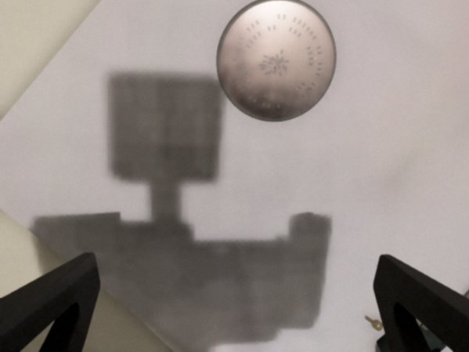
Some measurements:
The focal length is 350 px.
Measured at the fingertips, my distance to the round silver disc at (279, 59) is 3.4 inches.
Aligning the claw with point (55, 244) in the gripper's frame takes 3.6 inches left and 1.3 inches down.
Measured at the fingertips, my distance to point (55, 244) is 4.5 inches.
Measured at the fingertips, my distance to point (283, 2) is 4.1 inches.
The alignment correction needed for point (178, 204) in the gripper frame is 1.2 inches left and 0.5 inches down.
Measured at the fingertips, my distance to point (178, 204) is 2.8 inches.
